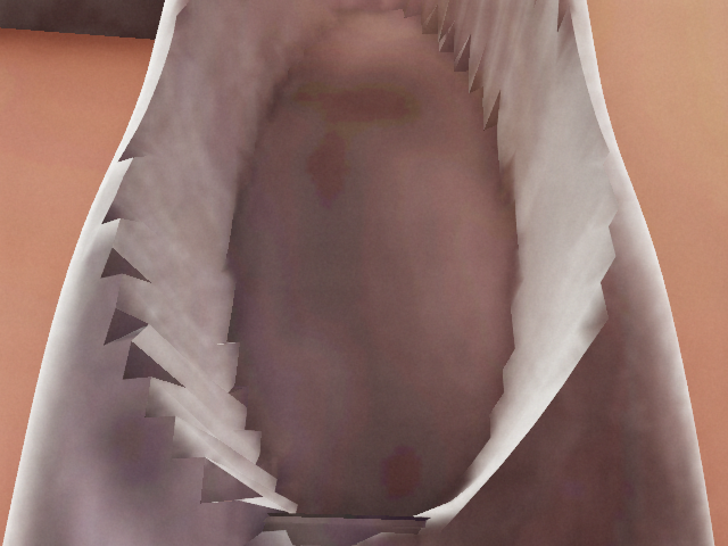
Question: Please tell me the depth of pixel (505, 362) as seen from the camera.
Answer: The depth is 106 mm.

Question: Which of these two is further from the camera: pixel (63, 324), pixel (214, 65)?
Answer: Pixel (214, 65), I'd say.

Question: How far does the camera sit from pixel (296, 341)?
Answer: About 107 mm.

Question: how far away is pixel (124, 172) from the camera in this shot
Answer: Maybe 76 mm.

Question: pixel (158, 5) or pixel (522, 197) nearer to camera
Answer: Pixel (522, 197), I think.

